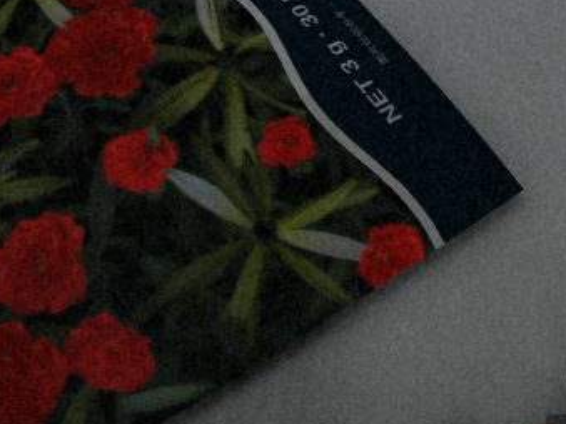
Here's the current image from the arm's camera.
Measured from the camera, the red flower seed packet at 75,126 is twelve centimetres away.
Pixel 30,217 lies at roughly eleven centimetres from the camera.
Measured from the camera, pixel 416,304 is twelve centimetres away.
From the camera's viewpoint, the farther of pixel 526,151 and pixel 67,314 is pixel 526,151.
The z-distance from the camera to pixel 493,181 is twelve centimetres.
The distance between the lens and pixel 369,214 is twelve centimetres.
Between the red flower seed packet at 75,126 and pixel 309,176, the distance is five centimetres.
